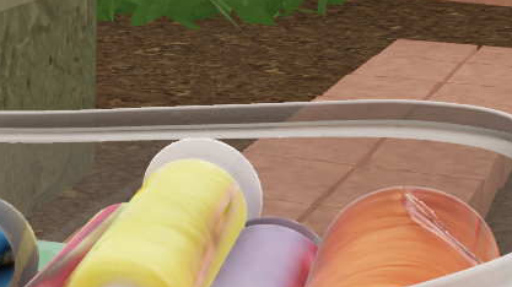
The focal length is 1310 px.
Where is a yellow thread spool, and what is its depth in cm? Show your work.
Pixel: (192, 218)
Edge pixels: (122, 209), (215, 275)
Size in pixels = sqrt((215 - 122)^2 + (275 - 209)^2) = 114 px
Real size: about 1.9 cm
Distance from the camera = focal length * real size / size in pixels = 1310 * 1.9 / 114 = 21.8 cm
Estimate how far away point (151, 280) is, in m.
0.20
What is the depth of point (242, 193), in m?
0.24
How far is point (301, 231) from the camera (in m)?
0.24
